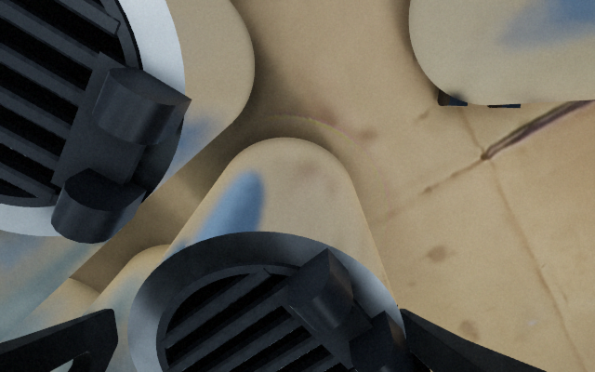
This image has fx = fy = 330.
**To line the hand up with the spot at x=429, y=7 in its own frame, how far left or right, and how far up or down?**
right 6.7 centimetres, up 11.3 centimetres

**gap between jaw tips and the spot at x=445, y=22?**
roughly 12.9 centimetres

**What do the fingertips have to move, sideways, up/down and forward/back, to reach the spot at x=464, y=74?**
right 8.0 centimetres, up 8.7 centimetres, forward 3.5 centimetres

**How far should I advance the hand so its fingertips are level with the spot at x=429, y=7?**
roughly 4.2 centimetres

